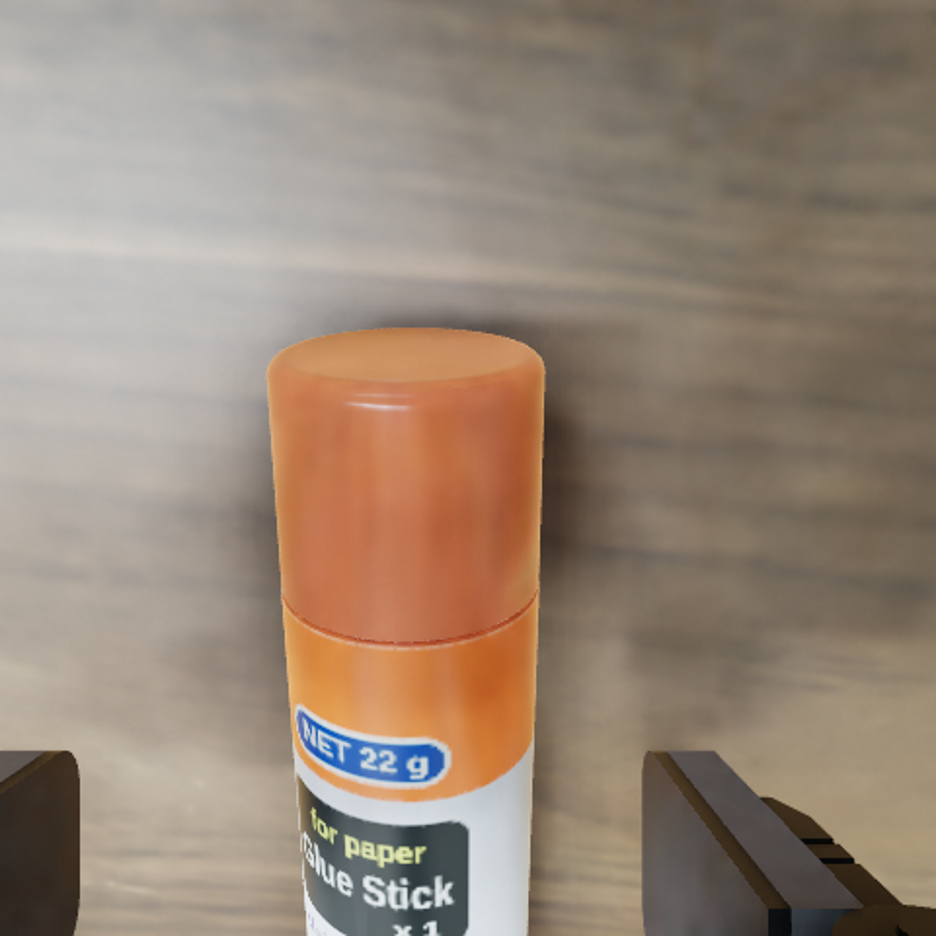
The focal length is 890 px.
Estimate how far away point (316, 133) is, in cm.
9.4
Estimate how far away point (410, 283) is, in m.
0.099
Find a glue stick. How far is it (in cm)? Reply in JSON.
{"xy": [379, 767], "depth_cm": 8.8}
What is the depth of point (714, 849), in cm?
7.1
